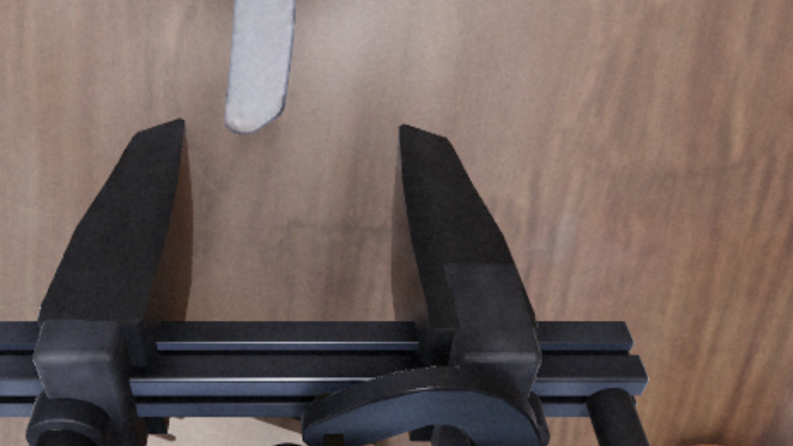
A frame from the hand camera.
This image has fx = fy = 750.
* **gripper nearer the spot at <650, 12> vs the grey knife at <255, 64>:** The grey knife at <255, 64>.
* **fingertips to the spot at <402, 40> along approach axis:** 0.086 metres.
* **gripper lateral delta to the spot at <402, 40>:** 0.032 metres to the right.
